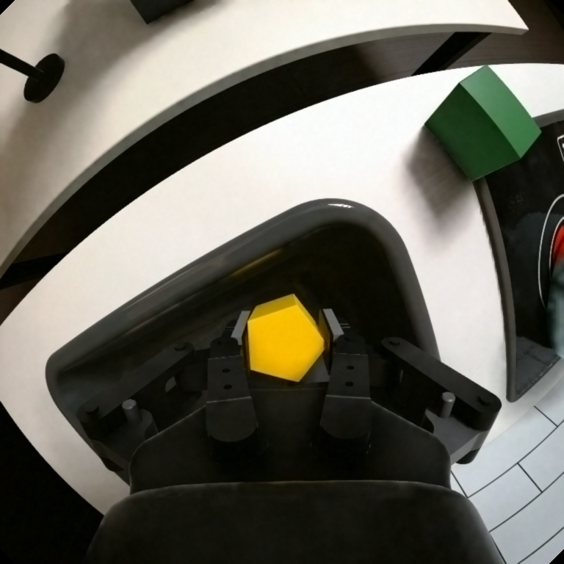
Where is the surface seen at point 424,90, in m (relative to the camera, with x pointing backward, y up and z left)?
(-0.098, 0.097, -0.073)

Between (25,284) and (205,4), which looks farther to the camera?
(25,284)

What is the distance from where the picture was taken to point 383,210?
0.365 feet

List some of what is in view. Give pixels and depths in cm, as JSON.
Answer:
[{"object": "yellow block", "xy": [283, 335], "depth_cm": 12.4}, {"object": "green block", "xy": [507, 128], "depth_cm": 6.3}]

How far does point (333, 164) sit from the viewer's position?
0.351 feet

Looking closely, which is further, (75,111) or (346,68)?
(346,68)

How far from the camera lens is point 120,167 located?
1.990 feet

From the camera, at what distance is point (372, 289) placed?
14.3 centimetres

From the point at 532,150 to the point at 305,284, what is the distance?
7.12 inches

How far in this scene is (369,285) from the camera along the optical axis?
0.144 metres

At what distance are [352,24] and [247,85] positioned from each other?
49.2cm

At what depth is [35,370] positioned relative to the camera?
127 millimetres

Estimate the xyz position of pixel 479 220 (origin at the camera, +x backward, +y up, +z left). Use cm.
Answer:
(-11.2, 3.2, -10.4)

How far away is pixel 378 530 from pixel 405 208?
120 mm

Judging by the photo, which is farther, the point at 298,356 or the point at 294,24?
the point at 294,24

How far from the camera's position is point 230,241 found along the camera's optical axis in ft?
0.361

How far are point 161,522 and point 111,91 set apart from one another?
0.328m

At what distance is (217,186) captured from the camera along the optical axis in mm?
108
